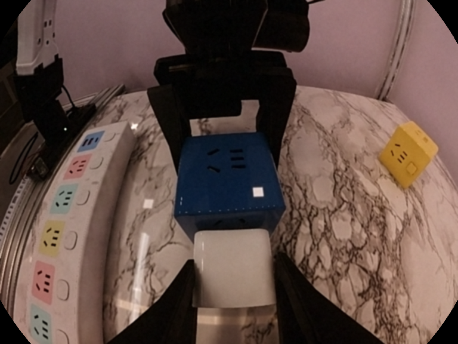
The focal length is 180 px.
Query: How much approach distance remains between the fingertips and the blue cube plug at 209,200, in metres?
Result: It's 0.015 m.
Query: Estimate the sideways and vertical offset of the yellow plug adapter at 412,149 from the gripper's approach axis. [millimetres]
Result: The gripper should go 211 mm to the right and 54 mm up.
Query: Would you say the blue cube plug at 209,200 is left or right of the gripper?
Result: Going by the photo, left.
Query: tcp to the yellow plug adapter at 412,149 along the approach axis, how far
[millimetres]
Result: 64 mm or so.
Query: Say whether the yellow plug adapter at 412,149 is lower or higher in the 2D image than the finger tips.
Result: In the 2D image, the yellow plug adapter at 412,149 appears higher than the finger tips.
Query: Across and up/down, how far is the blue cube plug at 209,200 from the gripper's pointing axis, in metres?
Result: The sideways and vertical offset from the gripper's axis to the blue cube plug at 209,200 is 0.012 m to the left and 0.035 m up.
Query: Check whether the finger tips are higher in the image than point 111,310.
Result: Yes.
